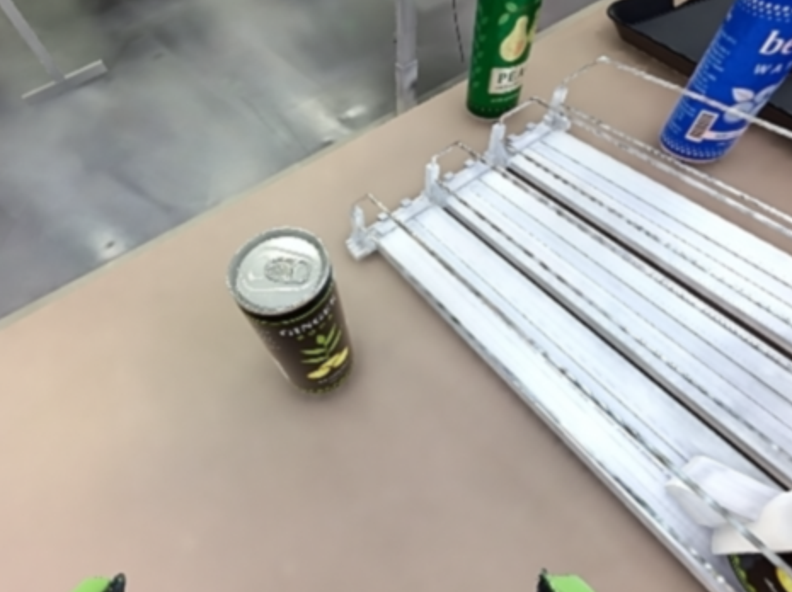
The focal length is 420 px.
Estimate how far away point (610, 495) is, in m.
0.230
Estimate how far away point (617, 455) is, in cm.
23.2
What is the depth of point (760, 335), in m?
0.267
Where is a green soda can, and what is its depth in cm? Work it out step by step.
Position in the image: (503, 11)
Opposite edges: (473, 26), (532, 39)
Size in pixels = sqrt((532 - 473)^2 + (39 - 26)^2) = 60 px
Physical size ≈ 5.2 cm
Depth = focal length * physical size / size in pixels = 420 * 5.2 / 60 = 36.4 cm
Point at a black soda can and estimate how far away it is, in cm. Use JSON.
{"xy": [304, 298], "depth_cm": 19.6}
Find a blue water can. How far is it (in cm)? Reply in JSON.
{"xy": [763, 26], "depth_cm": 27.0}
